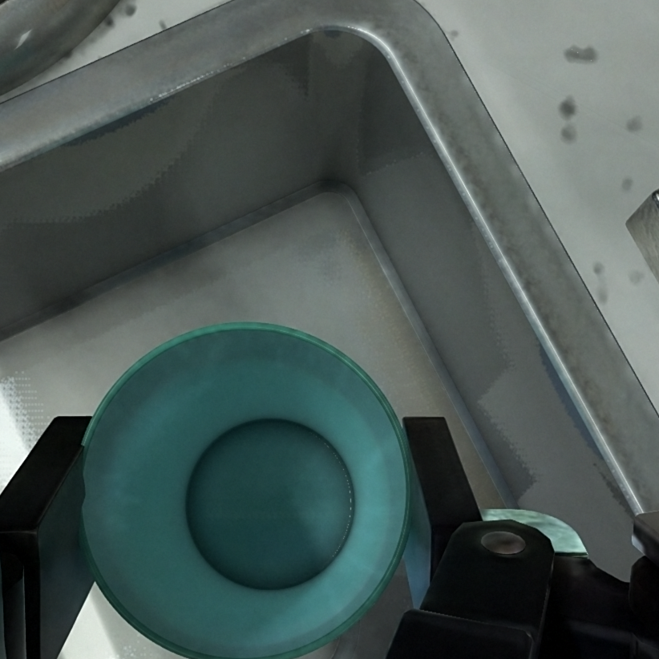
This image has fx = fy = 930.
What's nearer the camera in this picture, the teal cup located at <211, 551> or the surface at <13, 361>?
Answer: The teal cup located at <211, 551>
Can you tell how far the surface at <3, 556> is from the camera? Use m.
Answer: 0.107 m
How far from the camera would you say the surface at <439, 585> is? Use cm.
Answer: 9.2 cm
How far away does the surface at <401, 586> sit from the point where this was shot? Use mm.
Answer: 247 mm
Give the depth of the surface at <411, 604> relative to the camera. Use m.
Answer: 0.246 m
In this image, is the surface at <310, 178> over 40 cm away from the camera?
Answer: No
